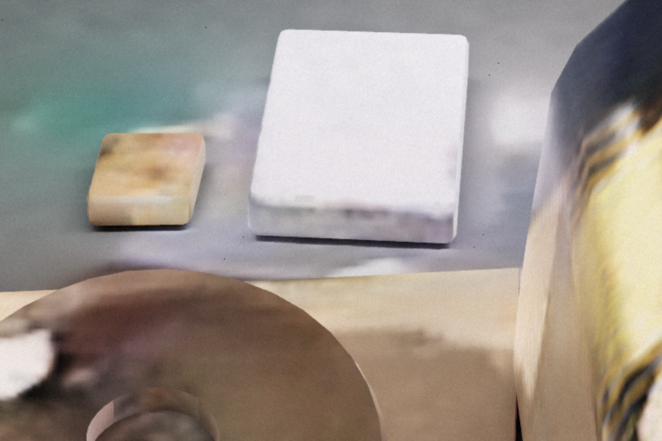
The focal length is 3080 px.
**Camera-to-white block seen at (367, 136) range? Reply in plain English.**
Its depth is about 631 mm.

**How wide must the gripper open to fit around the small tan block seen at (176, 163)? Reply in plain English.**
Approximately 23 mm.

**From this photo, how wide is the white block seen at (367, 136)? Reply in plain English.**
About 42 mm.

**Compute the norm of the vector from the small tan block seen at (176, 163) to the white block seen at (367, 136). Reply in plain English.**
The distance is about 40 mm.

